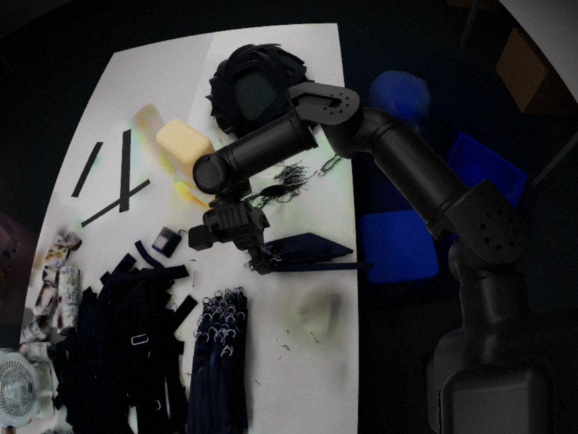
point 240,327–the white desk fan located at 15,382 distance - 74.8 centimeters
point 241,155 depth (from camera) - 58.1 centimeters
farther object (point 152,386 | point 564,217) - point 564,217
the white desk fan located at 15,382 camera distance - 66.9 centimeters
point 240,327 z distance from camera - 79.0 centimeters
